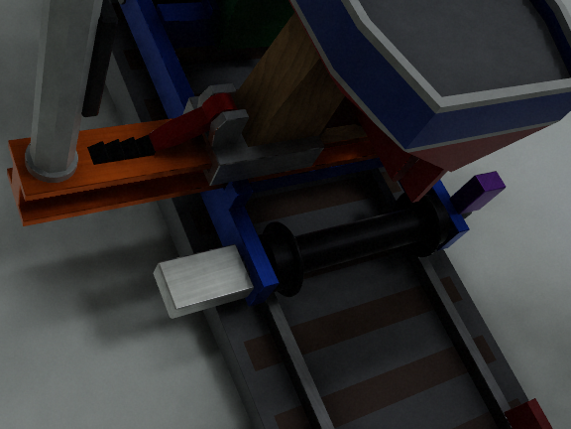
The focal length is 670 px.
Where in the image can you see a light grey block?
(175, 276)

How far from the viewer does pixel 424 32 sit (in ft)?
0.750

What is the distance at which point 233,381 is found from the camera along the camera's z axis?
297mm

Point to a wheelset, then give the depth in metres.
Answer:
(351, 241), 0.307 metres

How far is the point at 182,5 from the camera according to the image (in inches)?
13.24

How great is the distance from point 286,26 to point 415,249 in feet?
0.471

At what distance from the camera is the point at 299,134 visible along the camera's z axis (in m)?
0.277

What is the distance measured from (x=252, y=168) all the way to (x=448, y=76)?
88 millimetres

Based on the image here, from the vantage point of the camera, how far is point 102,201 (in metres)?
0.259

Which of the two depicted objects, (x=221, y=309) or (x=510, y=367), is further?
(x=510, y=367)

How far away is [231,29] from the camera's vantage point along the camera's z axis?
34.0 cm

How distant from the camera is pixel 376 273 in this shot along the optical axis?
0.339 meters

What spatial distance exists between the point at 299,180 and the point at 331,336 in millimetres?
74

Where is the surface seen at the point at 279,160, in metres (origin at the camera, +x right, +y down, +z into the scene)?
(-0.003, -0.022, 0.276)

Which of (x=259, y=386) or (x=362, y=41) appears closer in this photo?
(x=362, y=41)

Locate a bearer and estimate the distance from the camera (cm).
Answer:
(75, 162), 23.8 cm

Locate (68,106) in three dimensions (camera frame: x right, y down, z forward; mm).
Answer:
(-67, -33, 205)

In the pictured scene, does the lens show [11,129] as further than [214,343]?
Yes

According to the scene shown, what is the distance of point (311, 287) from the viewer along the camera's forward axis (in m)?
0.321

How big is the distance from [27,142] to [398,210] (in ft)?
0.608
